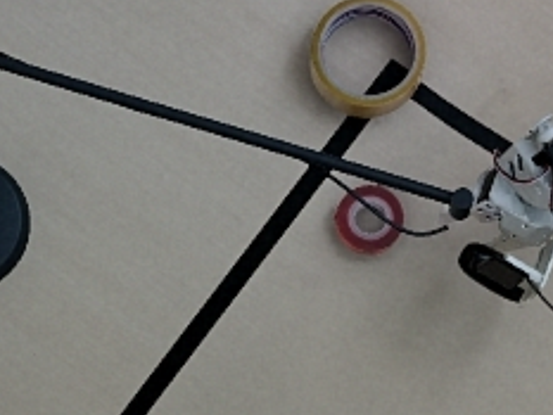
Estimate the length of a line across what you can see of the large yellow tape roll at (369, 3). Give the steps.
Physical span ≈ 9.4 cm
Edges: (311, 56), (424, 56)
Span in pixels = 424 − 311 = 113 px
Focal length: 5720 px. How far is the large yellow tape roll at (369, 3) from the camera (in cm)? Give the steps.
Distance = focal length × physical span / span in pixels = 5720 × 9.4 / 113 = 475.8 cm
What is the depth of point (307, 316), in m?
4.734
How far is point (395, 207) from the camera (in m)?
4.737
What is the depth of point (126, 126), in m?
4.775
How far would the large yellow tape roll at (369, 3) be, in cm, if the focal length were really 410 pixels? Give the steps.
Distance = focal length × physical span / span in pixels = 410 × 9.4 / 113 = 34.1 cm
